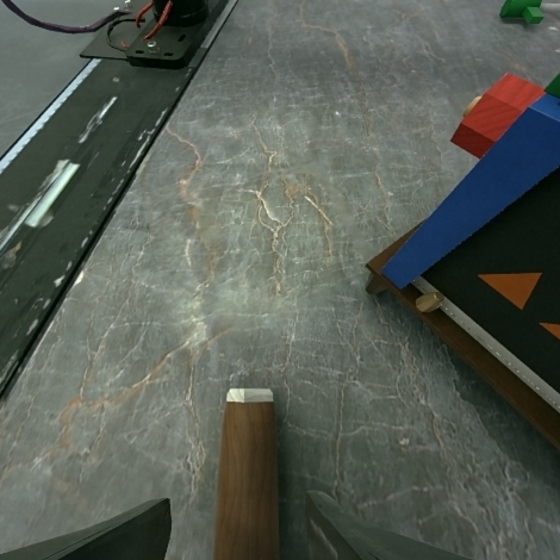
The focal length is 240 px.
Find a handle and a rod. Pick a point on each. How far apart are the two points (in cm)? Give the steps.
Handle: at (237, 498), depth: about 9.8 cm
Rod: at (509, 8), depth: about 27.5 cm
Offset across the image: about 49.8 cm
Depth offset = 27.5 - 9.8 = 17.7 cm
Straight-line distance = sqrt(offset across the image^2 + depth offset^2) = sqrt(49.8^2 + 17.7^2) = 52.9 cm
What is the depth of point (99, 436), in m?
0.134
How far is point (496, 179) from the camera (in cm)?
6.6
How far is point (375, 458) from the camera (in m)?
0.124
